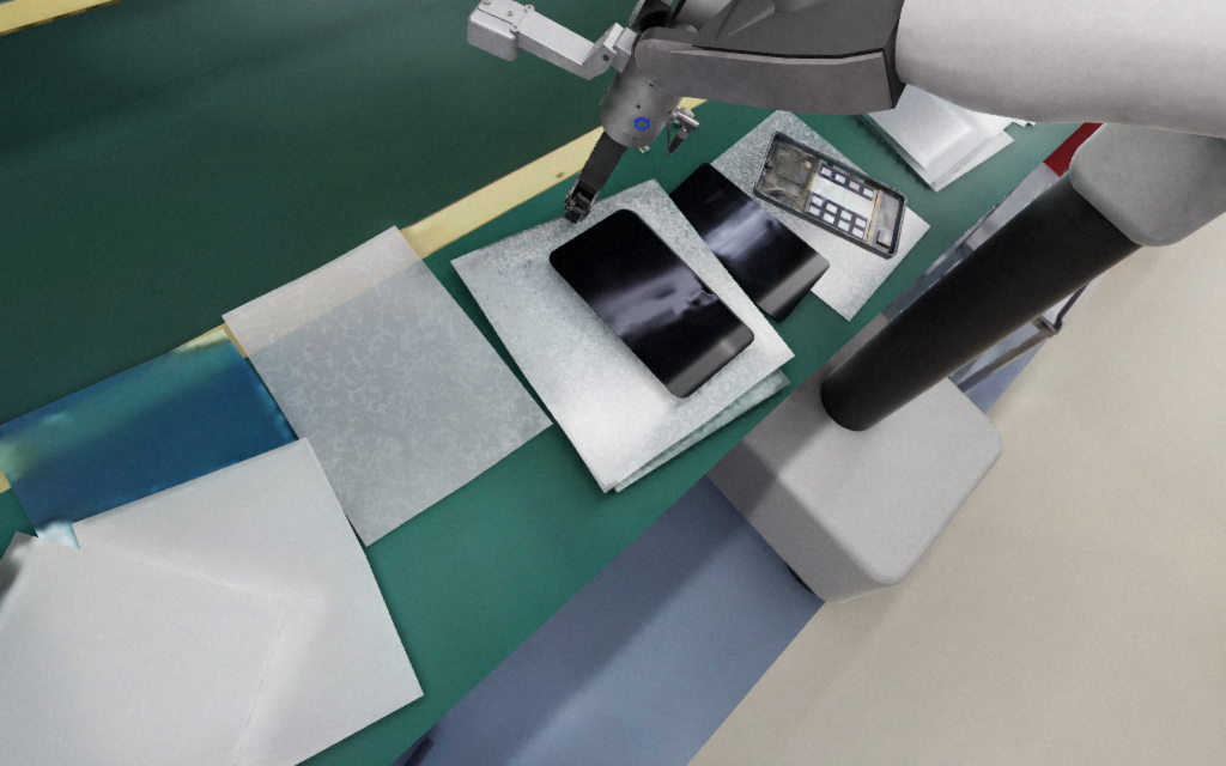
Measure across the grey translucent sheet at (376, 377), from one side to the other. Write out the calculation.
Physical span ≈ 19.2 cm
Edges: (294, 430), (470, 319)
Span in the image = √((470 - 294)² + (430 - 319)²) = 208 px
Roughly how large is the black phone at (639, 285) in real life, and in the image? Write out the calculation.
Physical span ≈ 19.7 cm
Edges: (587, 229), (719, 370)
Span in the image = √((719 - 587)² + (370 - 229)²) = 193 px
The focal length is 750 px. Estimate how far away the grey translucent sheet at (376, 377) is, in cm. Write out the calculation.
Distance from the camera = focal length × physical span / span in the image = 750 × 19.2 / 208 = 69.2 cm
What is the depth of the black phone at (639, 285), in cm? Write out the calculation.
Distance from the camera = focal length × physical span / span in the image = 750 × 19.7 / 193 = 76.6 cm
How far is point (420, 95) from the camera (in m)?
0.86
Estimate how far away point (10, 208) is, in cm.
67.4
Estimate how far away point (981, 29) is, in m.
0.41
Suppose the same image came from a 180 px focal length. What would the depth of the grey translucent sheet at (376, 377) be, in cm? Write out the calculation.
Distance from the camera = focal length × physical span / span in the image = 180 × 19.2 / 208 = 16.6 cm
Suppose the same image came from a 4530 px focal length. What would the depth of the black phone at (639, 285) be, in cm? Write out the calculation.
Distance from the camera = focal length × physical span / span in the image = 4530 × 19.7 / 193 = 462.4 cm
